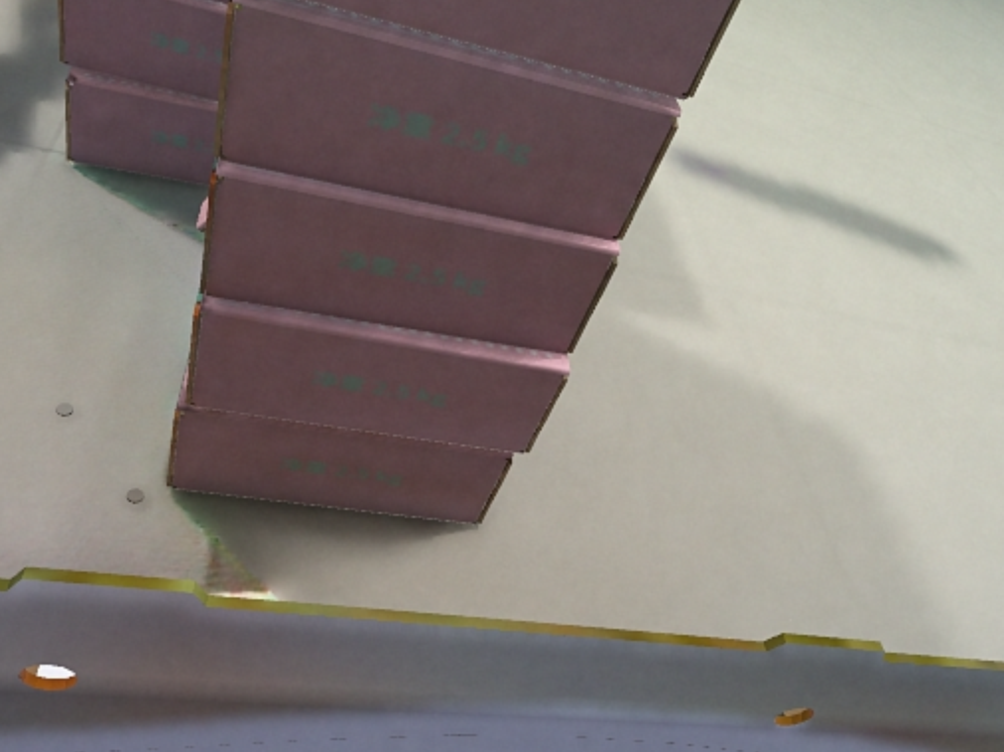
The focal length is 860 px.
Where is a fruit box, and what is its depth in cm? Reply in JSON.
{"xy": [544, 272], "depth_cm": 55.1}
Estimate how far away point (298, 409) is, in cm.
59.9
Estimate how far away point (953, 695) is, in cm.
25.3
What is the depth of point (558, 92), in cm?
47.1
